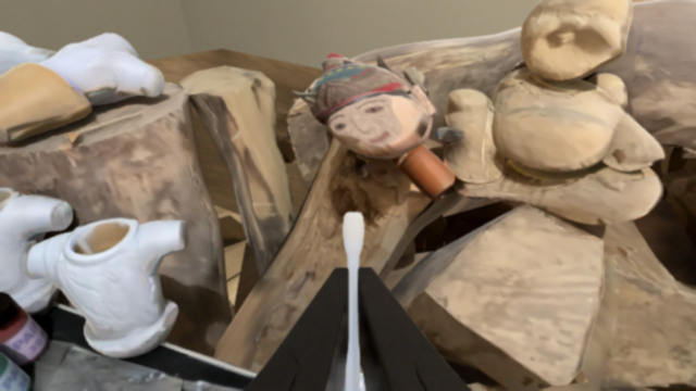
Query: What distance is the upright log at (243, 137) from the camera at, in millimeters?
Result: approx. 429 mm
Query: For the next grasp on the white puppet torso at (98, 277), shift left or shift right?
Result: left
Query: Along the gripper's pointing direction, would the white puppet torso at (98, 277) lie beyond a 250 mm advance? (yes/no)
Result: no
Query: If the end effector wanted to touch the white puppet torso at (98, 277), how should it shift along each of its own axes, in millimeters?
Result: 178 mm to the left, 88 mm down, 110 mm forward
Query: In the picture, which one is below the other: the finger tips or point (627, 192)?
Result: the finger tips
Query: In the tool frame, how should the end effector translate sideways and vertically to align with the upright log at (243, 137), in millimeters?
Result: 135 mm to the left, 49 mm down
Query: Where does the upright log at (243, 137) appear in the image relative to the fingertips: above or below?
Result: above
